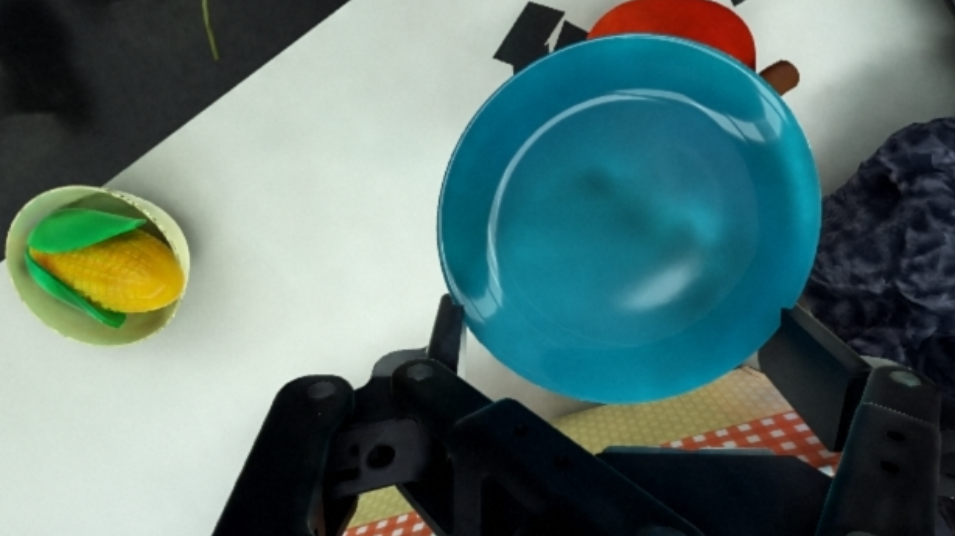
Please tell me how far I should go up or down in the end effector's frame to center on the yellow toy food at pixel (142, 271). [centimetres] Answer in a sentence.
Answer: The TCP, moving up or down in the end effector's frame to center on the yellow toy food at pixel (142, 271), needs to go 1.9 cm down.
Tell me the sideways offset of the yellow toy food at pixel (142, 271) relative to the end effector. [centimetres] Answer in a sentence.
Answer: The side offset from the fingertips to the yellow toy food at pixel (142, 271) works out to 19.0 cm to the left.
